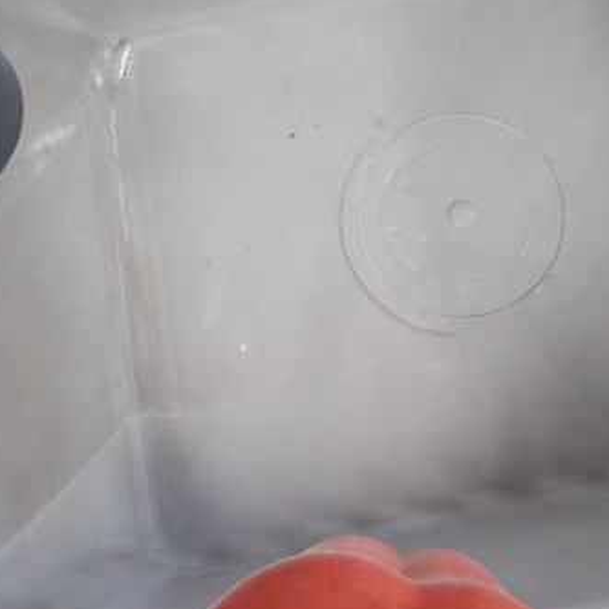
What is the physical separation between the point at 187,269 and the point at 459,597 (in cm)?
15.8

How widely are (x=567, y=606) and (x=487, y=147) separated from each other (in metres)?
0.121

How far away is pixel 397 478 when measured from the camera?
220mm

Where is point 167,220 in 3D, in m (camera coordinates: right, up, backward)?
(-0.038, 0.024, -0.235)

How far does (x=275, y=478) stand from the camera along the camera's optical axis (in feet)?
0.738

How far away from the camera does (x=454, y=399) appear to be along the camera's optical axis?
0.718 feet

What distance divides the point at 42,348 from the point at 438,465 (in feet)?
0.333

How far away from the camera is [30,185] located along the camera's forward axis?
0.211 meters

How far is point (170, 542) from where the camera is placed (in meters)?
0.228

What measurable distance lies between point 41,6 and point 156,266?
7.4cm

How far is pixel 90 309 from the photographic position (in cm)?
22.2

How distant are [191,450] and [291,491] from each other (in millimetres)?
29

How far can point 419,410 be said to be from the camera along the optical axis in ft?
0.722

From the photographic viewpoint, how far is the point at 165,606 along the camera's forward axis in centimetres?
20.4

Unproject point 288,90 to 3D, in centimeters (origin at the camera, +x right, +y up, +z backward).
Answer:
(-0.5, 6.1, -23.2)

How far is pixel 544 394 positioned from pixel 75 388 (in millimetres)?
117

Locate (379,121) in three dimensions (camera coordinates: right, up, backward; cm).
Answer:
(2.1, 5.1, -22.8)

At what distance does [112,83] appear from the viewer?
9.48 inches
